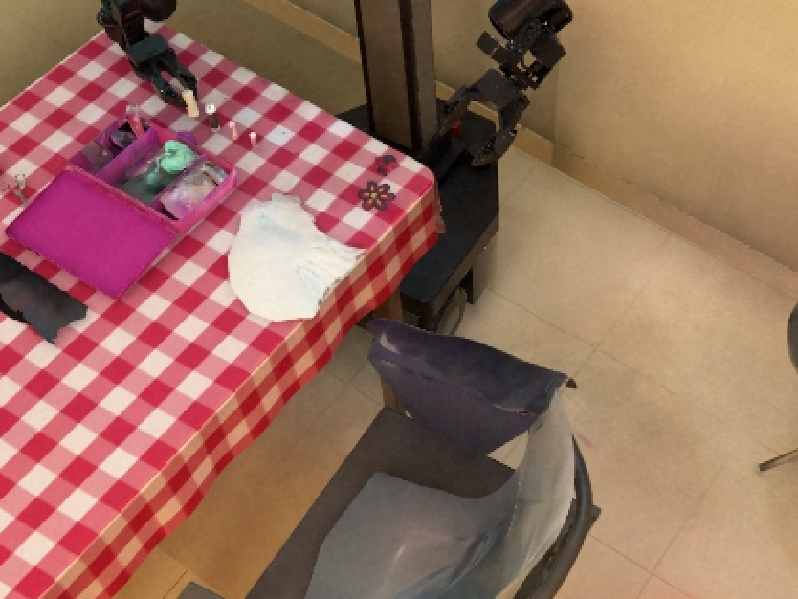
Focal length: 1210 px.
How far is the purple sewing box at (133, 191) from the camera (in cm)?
237.5
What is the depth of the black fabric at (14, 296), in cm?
217.8
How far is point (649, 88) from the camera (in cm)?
303.4
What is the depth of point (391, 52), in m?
2.727
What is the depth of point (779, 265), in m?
3.211
